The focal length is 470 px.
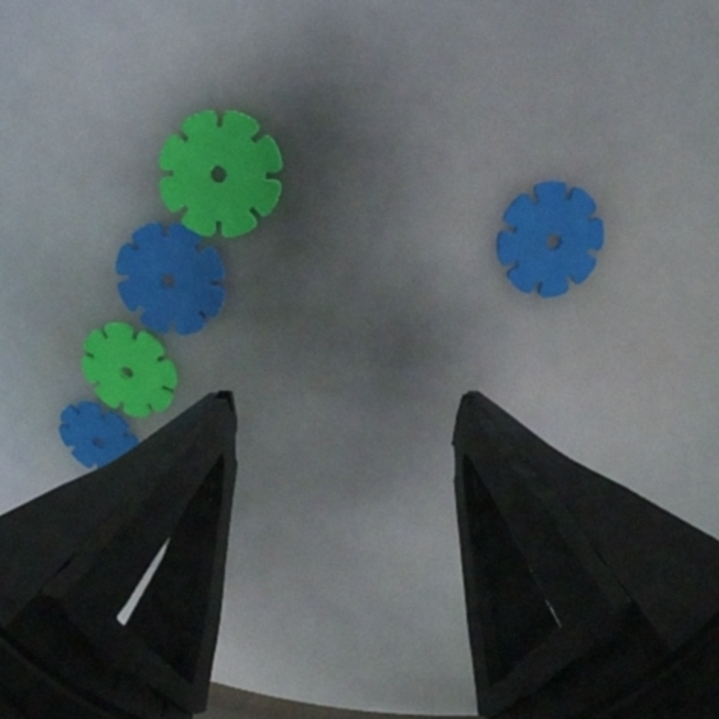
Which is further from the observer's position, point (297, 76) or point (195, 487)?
point (297, 76)

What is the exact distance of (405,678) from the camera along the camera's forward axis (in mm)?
250

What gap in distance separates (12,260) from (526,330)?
0.530 feet

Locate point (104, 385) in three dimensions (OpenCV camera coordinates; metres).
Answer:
(-0.082, 0.011, 0.136)

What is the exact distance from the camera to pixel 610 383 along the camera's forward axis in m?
0.144

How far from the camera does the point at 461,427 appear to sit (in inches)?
3.75

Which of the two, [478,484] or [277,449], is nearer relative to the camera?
[478,484]

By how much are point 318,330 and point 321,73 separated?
0.069 meters

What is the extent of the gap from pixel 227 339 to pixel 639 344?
0.132 meters

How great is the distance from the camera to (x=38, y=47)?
8.6 cm

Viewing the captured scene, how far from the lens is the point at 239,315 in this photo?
0.127 metres

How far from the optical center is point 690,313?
13.4 centimetres

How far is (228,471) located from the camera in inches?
3.75

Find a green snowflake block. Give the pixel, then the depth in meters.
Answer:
(145, 350), 0.129 meters

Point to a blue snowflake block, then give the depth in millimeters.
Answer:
[566,222], 115 millimeters

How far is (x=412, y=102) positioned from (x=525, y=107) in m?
0.030

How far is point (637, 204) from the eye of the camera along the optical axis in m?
0.115

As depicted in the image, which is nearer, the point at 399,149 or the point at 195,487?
the point at 195,487

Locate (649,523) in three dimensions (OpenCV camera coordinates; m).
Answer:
(0.035, 0.021, 0.047)
